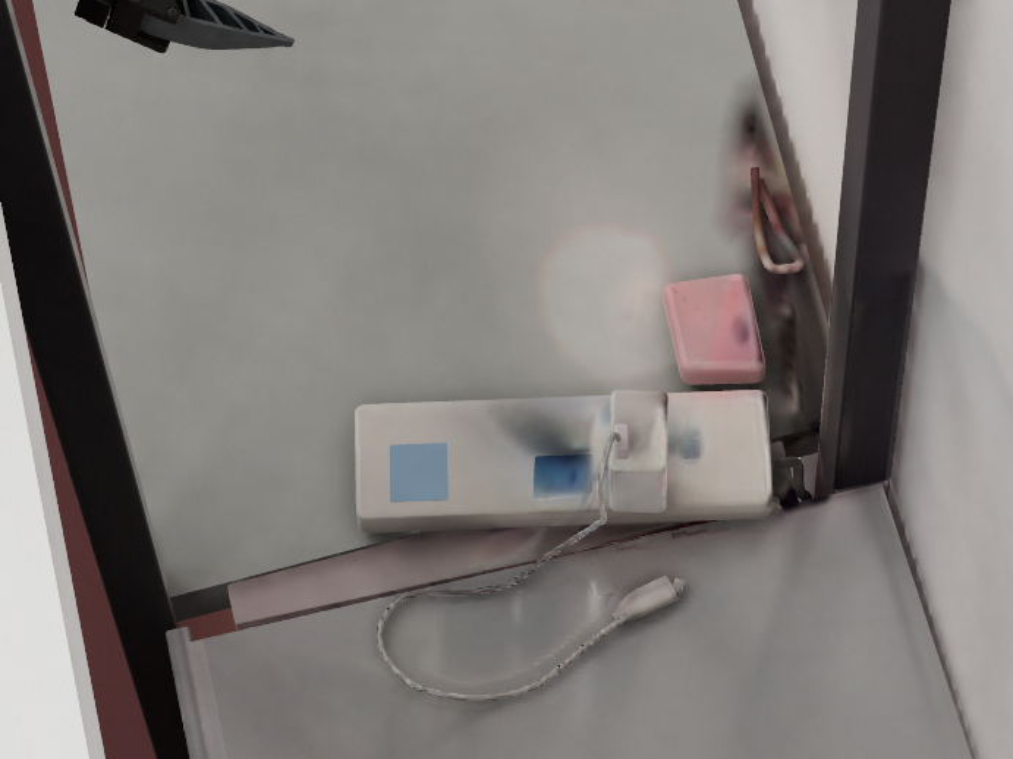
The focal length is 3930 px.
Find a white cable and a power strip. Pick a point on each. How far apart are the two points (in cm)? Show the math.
White cable: at (661, 588), depth ≈ 203.1 cm
Power strip: at (499, 457), depth ≈ 204.4 cm
Offset in the image plane ≈ 10.8 cm
Depth offset = 204.4 - 203.1 = 1.3 cm
Straight-line distance = √(offset in the image plane² + depth offset²) = √(10.8² + 1.3²) = 10.9 cm
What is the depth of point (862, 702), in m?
2.010
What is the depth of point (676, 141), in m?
2.156
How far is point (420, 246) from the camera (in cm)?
213.1
